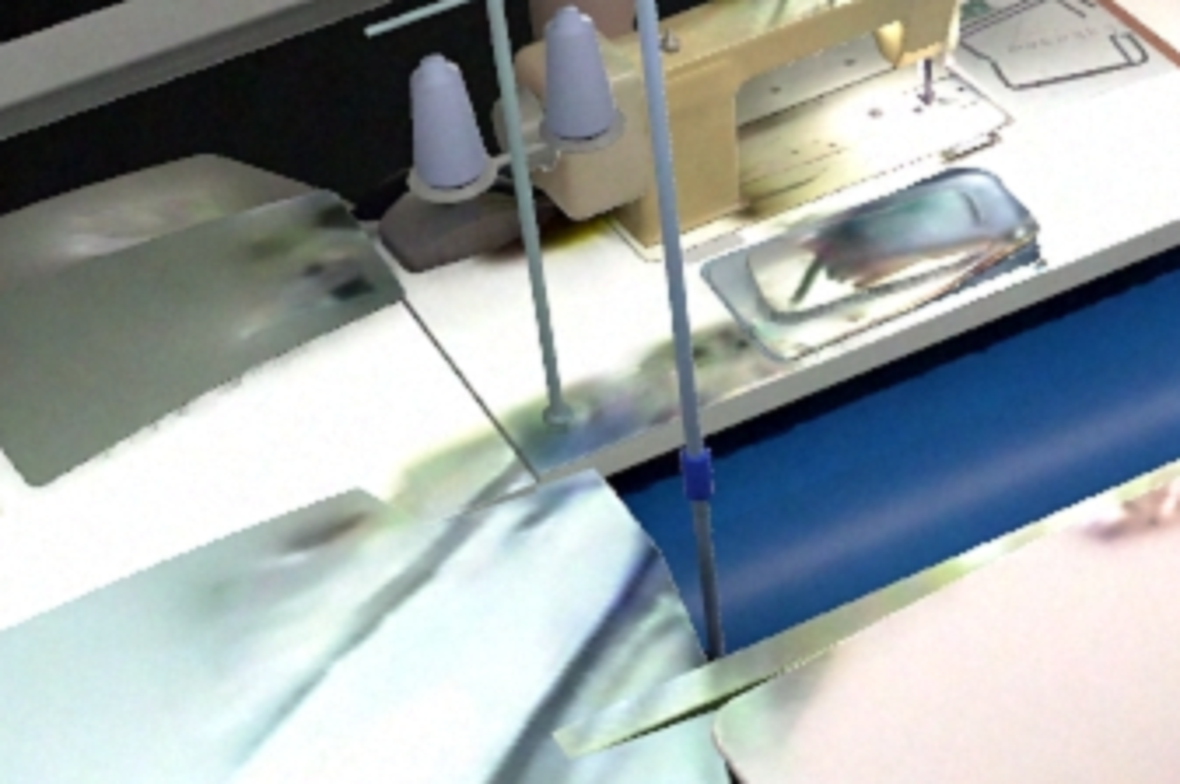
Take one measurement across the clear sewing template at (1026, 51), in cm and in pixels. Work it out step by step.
True size ≈ 22.5 cm
Edges: (963, 72), (1136, 17)
Size in the image = √((1136 − 963)² + (72 − 17)²) = 182 px
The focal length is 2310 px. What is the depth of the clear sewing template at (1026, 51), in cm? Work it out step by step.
Depth = focal length × true size / size in the image = 2310 × 22.5 / 182 = 285.6 cm
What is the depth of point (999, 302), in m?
2.413
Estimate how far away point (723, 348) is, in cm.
240.0
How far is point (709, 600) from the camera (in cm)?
232.3
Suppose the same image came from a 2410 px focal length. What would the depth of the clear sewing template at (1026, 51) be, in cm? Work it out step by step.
Depth = focal length × true size / size in the image = 2410 × 22.5 / 182 = 297.9 cm
